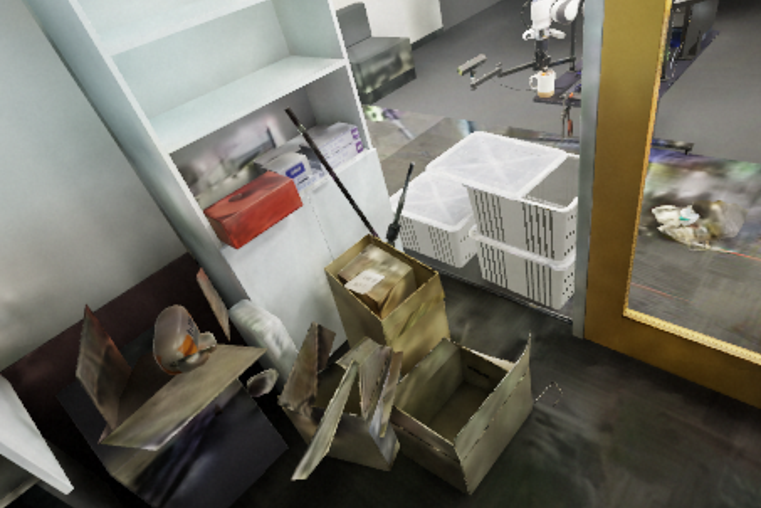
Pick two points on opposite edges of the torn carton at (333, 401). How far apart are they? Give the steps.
Real size ≈ 39.0 cm
Opposite edges: (277, 399), (392, 404)
Apparent size = √((392 − 277)² + (404 − 399)²) = 115 px
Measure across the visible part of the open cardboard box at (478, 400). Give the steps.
Real size ≈ 48.6 cm
Opposite edges: (421, 360), (517, 429)
Apparent size = √((517 − 421)² + (429 − 360)²) = 118 px
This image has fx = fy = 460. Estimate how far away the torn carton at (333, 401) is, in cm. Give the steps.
Distance from the camera = focal length × real size ÷ apparent size = 460 × 39.0 ÷ 115 = 156.0 cm
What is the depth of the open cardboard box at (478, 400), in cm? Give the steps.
Distance from the camera = focal length × real size ÷ apparent size = 460 × 48.6 ÷ 118 = 189.5 cm
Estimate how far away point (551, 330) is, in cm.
225.6
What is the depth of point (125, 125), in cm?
154.4
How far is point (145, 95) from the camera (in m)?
1.720
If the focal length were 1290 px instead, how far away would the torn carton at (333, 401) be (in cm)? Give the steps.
Distance from the camera = focal length × real size ÷ apparent size = 1290 × 39.0 ÷ 115 = 437.5 cm
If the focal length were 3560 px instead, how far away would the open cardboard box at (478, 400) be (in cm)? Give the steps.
Distance from the camera = focal length × real size ÷ apparent size = 3560 × 48.6 ÷ 118 = 1466.2 cm
